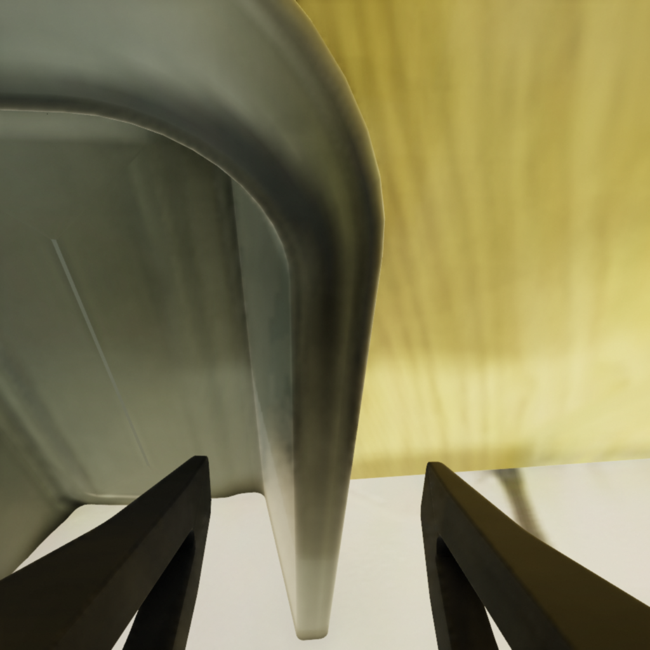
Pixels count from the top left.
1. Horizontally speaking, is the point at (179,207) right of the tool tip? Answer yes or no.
No.
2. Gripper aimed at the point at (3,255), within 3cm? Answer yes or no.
No.
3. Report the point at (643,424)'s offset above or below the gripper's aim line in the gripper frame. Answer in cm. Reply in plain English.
It's 2.6cm down in the gripper's frame.
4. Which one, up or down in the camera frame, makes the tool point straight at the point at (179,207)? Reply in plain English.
Move up in the image.
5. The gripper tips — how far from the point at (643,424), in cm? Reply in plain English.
12.3cm in a straight line.
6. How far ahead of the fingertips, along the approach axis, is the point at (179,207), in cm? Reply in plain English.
Still 2.6cm.
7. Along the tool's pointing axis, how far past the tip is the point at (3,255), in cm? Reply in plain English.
The point at (3,255) is 3.1cm ahead.
